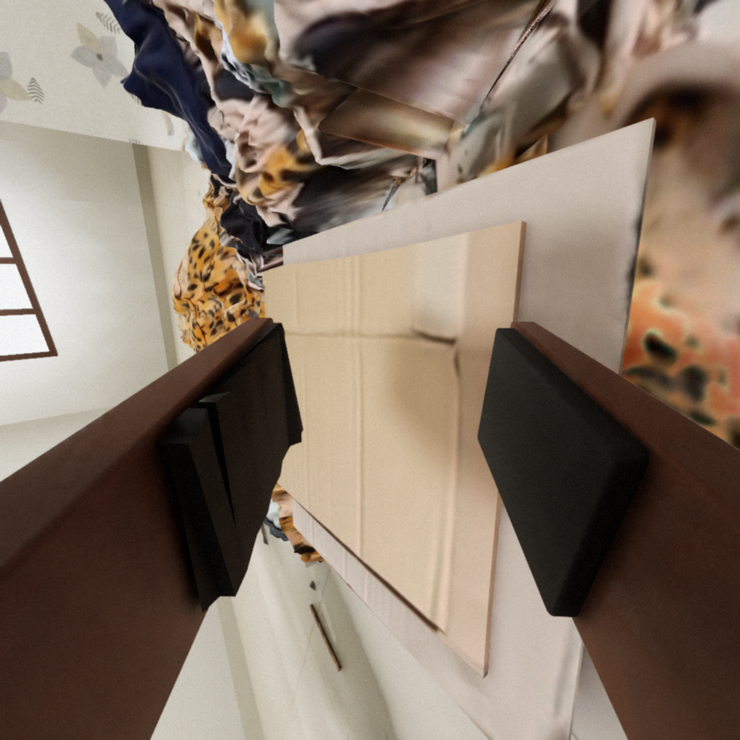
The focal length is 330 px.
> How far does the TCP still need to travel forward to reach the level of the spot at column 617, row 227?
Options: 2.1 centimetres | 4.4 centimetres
4.4 centimetres
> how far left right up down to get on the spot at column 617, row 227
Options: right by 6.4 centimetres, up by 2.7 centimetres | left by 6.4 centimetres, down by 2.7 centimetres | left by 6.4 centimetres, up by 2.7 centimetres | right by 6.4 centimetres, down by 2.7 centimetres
right by 6.4 centimetres, up by 2.7 centimetres
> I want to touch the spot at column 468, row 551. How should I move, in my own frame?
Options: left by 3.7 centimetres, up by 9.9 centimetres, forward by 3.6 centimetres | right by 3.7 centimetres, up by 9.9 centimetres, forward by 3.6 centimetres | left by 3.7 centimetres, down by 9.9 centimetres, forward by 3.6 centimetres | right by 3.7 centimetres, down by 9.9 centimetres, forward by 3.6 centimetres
right by 3.7 centimetres, down by 9.9 centimetres, forward by 3.6 centimetres
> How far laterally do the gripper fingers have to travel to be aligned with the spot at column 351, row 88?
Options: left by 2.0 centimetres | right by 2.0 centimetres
left by 2.0 centimetres
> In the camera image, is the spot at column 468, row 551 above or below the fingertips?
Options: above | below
below
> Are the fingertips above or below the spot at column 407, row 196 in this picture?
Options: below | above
below
